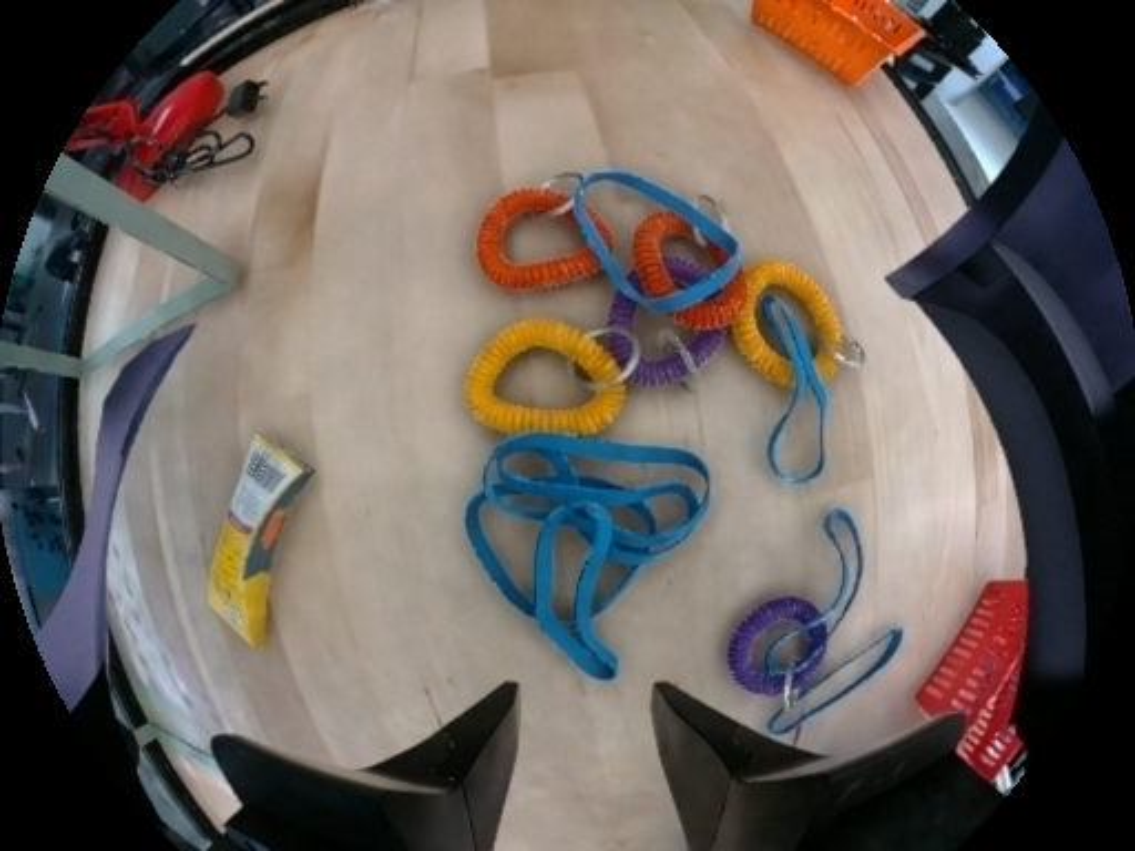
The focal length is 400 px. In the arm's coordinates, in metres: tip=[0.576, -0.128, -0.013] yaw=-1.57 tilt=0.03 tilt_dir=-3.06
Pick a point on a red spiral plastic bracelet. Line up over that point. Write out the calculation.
Red spiral plastic bracelet: at (486, 264)
Where the gripper would land: (580, 634)
Error right in the image ≈ -0.034 m
Error up in the image ≈ 0.137 m
Image right, in the arm's axes = (cos(yaw), sin(yaw)) = (cos(-1.57), sin(-1.57)) = (0.001, -1.000)
Image up, in the arm's axes = (-sin(yaw), cos(yaw)) = (1.000, 0.001)
Move = error right × image right + error up × image up = -0.034 × (0.001, -1.000) + 0.137 × (1.000, 0.001) = (0.137, 0.034) m
New position = tip + move = (0.576, -0.128) + (0.137, 0.034) = (0.713, -0.094) m
Length of the move = √(0.137² + 0.034²) = 0.141 m
Already lined up (within 0.02 m)? 0.141 ≥ 0.02, so no
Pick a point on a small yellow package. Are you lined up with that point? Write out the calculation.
Small yellow package: at (253, 521)
Where the gripper would land: (580, 634)
Error right in the image ≈ -0.126 m
Error up in the image ≈ 0.040 m
Image right, in the arm's axes = (cos(yaw), sin(yaw)) = (cos(-1.57), sin(-1.57)) = (0.001, -1.000)
Image up, in the arm's axes = (-sin(yaw), cos(yaw)) = (1.000, 0.001)
Move = error right × image right + error up × image up = -0.126 × (0.001, -1.000) + 0.040 × (1.000, 0.001) = (0.040, 0.126) m
New position = tip + move = (0.576, -0.128) + (0.040, 0.126) = (0.616, -0.002) m
Length of the move = √(0.040² + 0.126²) = 0.132 m
Lined up (within 0.02 m)? 0.132 ≥ 0.02, so no
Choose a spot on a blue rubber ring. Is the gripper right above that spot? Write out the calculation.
Blue rubber ring: at (608, 262)
Where the gripper would land: (580, 634)
Error right in the image ≈ 0.009 m
Error up in the image ≈ 0.135 m
Image right, in the arm's axes = (cos(yaw), sin(yaw)) = (cos(-1.57), sin(-1.57)) = (0.001, -1.000)
Image up, in the arm's axes = (-sin(yaw), cos(yaw)) = (1.000, 0.001)
Move = error right × image right + error up × image up = 0.009 × (0.001, -1.000) + 0.135 × (1.000, 0.001) = (0.135, -0.009) m
New position = tip + move = (0.576, -0.128) + (0.135, -0.009) = (0.711, -0.137) m
Length of the move = √(0.135² + (-0.009)²) = 0.135 m
Lined up (within 0.02 m)? 0.135 ≥ 0.02, so no
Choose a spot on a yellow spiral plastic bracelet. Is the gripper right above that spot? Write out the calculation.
Yellow spiral plastic bracelet: at (522, 340)
Where the gripper would land: (580, 634)
Error right in the image ≈ -0.020 m
Error up in the image ≈ 0.107 m
Image right, in the arm's axes = (cos(yaw), sin(yaw)) = (cos(-1.57), sin(-1.57)) = (0.001, -1.000)
Image up, in the arm's axes = (-sin(yaw), cos(yaw)) = (1.000, 0.001)
Move = error right × image right + error up × image up = -0.020 × (0.001, -1.000) + 0.107 × (1.000, 0.001) = (0.107, 0.020) m
New position = tip + move = (0.576, -0.128) + (0.107, 0.020) = (0.683, -0.108) m
Length of the move = √(0.107² + 0.020²) = 0.109 m
Lined up (within 0.02 m)? 0.109 ≥ 0.02, so no
